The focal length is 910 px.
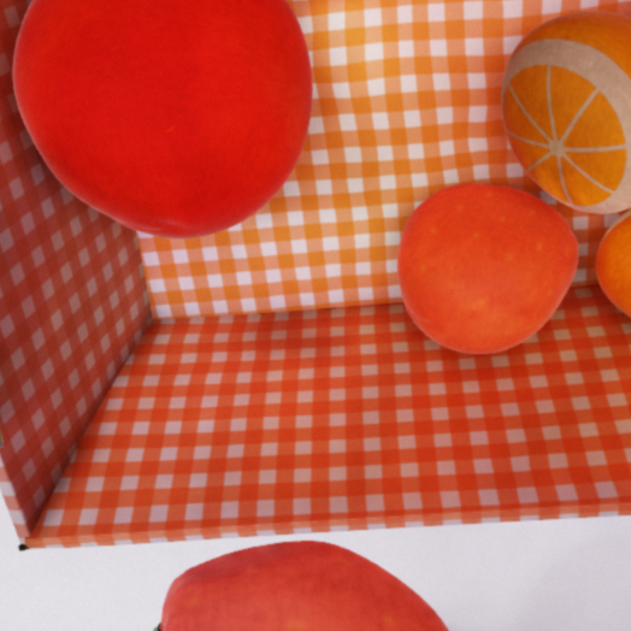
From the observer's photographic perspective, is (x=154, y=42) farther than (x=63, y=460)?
No

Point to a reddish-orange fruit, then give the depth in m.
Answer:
[464,287], 0.267 m

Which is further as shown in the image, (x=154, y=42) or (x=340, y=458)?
(x=340, y=458)

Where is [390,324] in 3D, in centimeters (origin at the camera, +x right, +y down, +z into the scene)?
(2.6, 0.3, 31.4)

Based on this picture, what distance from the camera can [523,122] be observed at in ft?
0.832

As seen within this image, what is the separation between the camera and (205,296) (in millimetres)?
326

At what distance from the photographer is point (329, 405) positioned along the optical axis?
287 millimetres

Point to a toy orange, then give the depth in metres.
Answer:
(570, 130), 0.243 metres

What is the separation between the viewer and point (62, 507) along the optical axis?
0.270 metres

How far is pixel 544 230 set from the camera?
0.276m

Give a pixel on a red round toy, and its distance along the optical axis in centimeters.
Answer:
(136,83), 21.1 centimeters

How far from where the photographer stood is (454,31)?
27.6cm

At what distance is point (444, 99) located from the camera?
28.6 cm

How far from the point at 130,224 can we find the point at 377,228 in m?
0.097

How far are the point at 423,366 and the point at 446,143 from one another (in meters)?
0.072

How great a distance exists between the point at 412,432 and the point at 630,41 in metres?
0.123

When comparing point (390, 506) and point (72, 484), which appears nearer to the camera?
point (390, 506)

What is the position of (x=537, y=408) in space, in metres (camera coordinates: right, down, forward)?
(0.067, 0.028, 0.275)

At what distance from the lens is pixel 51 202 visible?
0.268 metres

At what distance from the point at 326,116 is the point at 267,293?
0.068m
